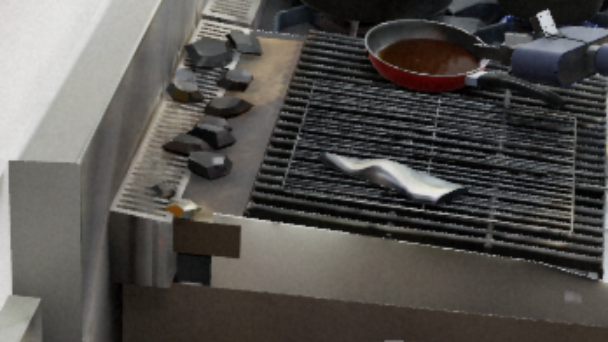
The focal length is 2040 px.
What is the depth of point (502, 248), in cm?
258.7
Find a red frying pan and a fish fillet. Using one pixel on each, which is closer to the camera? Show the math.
Red frying pan: pixel (439, 51), depth: about 303.8 cm
Fish fillet: pixel (432, 189), depth: about 264.4 cm
Depths: 264.4 < 303.8
Closer: fish fillet
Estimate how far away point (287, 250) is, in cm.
259.1
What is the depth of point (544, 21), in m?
2.824
